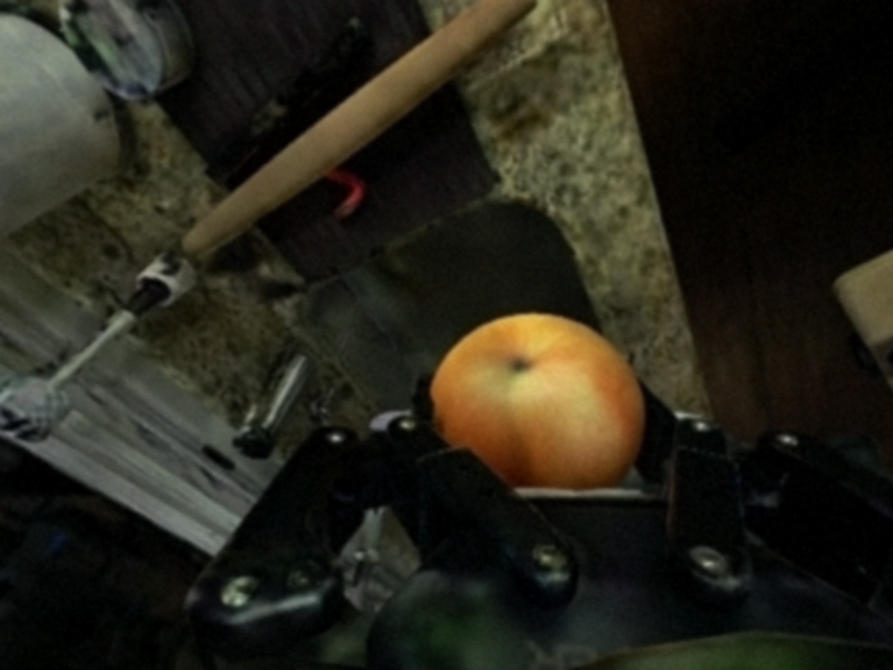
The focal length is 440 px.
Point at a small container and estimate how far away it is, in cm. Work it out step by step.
Location: (112, 11)
Edges: (78, 59), (173, 2)
Apparent span = √((173 − 78)² + (59 − 2)²) = 111 px
Real span ≈ 9.7 cm
Distance from the camera = focal length × real span / apparent span = 440 × 9.7 / 111 = 38.5 cm
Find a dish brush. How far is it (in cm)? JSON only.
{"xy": [172, 276], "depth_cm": 59.1}
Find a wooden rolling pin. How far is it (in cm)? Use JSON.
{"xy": [377, 110], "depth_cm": 40.4}
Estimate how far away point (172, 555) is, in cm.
64.4
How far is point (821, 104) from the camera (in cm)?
112.4
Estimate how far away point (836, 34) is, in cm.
102.9
